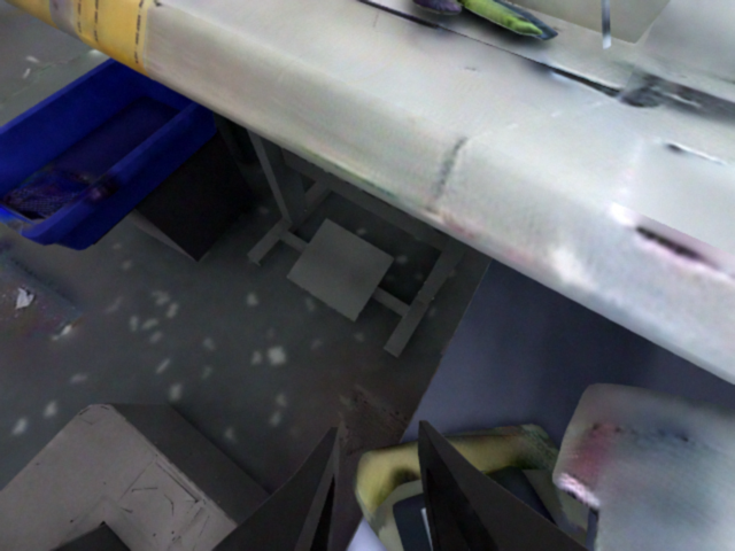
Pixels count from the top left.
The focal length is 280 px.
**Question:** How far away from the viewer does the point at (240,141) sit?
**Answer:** Approximately 41.5 inches.

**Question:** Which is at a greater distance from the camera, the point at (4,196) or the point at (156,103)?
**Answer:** the point at (156,103)

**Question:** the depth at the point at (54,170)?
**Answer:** It's 28.1 inches away.

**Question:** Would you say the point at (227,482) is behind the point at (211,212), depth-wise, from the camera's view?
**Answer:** No.

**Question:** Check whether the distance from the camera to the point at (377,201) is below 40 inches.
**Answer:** Yes.

